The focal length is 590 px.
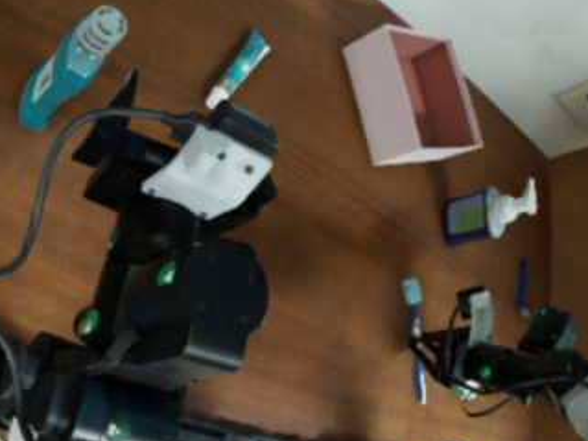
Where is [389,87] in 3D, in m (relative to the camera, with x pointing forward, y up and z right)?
(0.842, 0.187, 0.144)

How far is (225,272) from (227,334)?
0.108 feet

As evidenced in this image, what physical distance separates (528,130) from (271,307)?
34.56 inches

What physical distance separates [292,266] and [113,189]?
1.236 ft

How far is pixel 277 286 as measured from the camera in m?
0.715

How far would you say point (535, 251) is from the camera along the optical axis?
123.3 cm

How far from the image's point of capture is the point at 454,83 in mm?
971

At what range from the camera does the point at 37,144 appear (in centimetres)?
53.8

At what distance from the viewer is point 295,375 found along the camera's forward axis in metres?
0.712

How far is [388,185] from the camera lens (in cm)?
90.2

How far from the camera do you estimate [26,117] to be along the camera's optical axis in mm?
506

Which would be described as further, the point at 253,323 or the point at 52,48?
the point at 52,48

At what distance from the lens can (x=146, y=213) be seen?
1.220 feet

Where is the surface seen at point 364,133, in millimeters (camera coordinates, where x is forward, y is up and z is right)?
(887, 128, 108)

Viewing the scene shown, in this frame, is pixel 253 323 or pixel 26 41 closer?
pixel 253 323

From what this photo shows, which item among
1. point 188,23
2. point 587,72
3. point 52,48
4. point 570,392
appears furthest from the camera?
point 587,72

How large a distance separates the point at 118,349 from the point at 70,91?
249 mm
